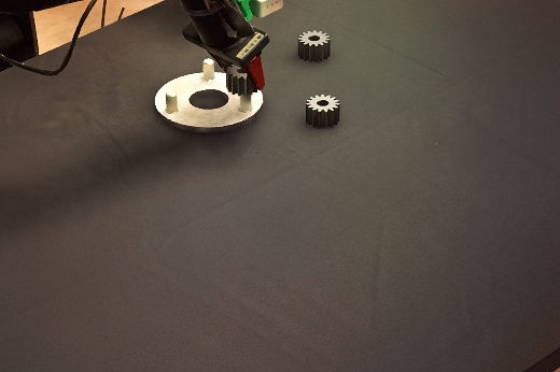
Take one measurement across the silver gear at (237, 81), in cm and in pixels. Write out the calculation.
True size ~ 4.5 cm
Edge pixels: (228, 66), (246, 96)
Size in pixels = sqrt((246 - 228)**2 + (96 - 66)**2) = 35 px
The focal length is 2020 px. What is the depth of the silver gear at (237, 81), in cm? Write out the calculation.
Depth = focal length * true size / size in pixels = 2020 * 4.5 / 35 = 259.7 cm
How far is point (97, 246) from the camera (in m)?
2.315
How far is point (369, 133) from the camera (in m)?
2.509
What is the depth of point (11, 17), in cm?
303.1
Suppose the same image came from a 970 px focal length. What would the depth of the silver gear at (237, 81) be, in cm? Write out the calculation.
Depth = focal length * true size / size in pixels = 970 * 4.5 / 35 = 124.7 cm
